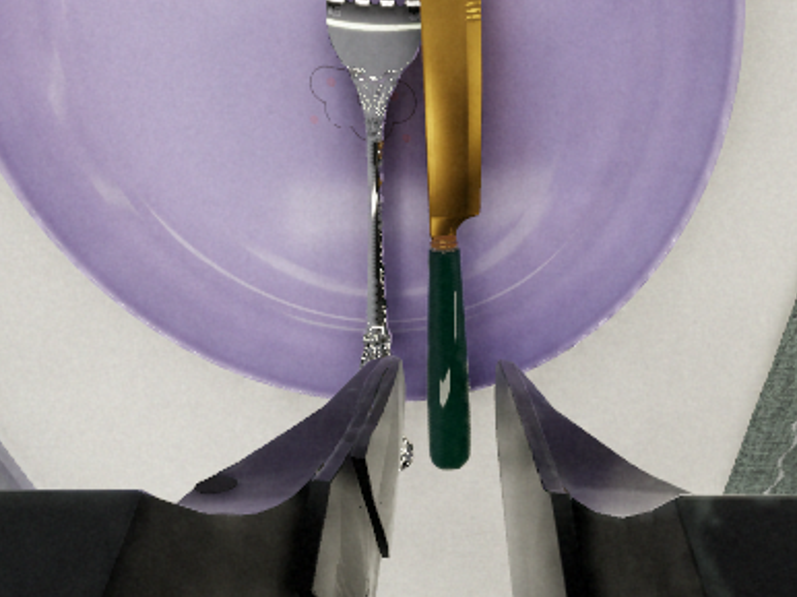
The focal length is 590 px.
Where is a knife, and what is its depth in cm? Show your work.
Position in the image: (447, 79)
Opposite edges: (427, 166), (480, 165)
Apparent size = √((480 − 427)² + (166 − 165)²) = 53 px
Actual size ≈ 1.5 cm
Distance = focal length × actual size / apparent size = 590 × 1.5 / 53 = 16.7 cm
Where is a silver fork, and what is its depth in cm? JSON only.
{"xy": [378, 46], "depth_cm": 16.2}
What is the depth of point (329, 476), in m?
0.081
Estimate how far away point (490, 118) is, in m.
0.178
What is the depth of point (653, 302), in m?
0.223
